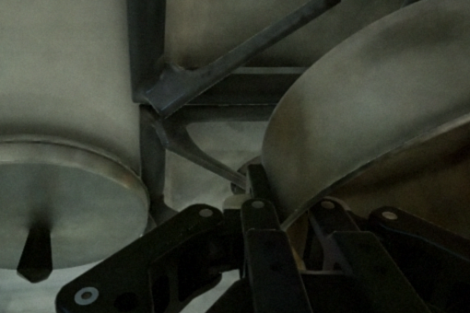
Query: Is it a move to the right to line the TCP up with the silver pot lid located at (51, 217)?
Result: no
Query: Is it a move to the right to line the TCP up with the burner grate located at (222, 75)?
Result: no
Query: What is the up/down distance the TCP must travel in the tool frame to align with the burner grate located at (222, 75) in cm?
Result: Around 4.5cm up, I think.
Query: how far till the fingertips are even with the silver pot lid
(Unit: cm)
Result: 6.2cm more.
Query: How far should I advance the hand so its fingertips are level with the burner grate located at (222, 75) in cm?
Result: About 3.2cm.
